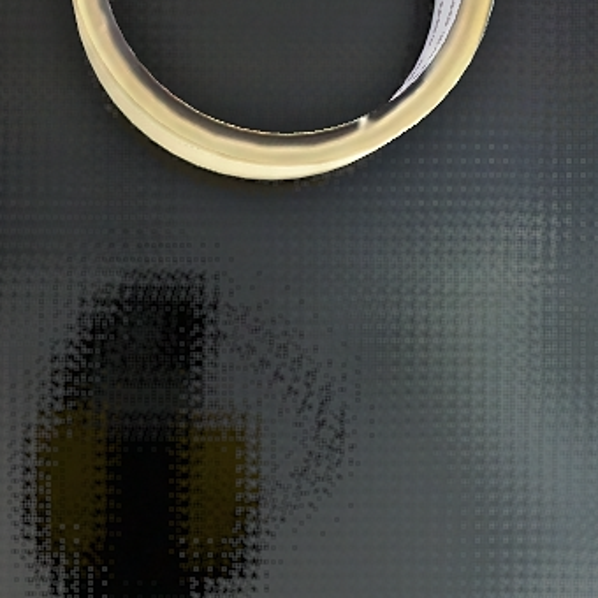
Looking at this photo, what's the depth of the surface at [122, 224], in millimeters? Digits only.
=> 294
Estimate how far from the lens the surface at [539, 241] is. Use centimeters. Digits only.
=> 30.5
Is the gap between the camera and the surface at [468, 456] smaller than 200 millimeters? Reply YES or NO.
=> NO
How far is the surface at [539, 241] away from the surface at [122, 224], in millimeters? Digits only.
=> 97
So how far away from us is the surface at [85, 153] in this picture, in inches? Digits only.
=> 11.5
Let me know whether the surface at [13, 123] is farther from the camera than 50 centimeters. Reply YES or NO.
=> NO
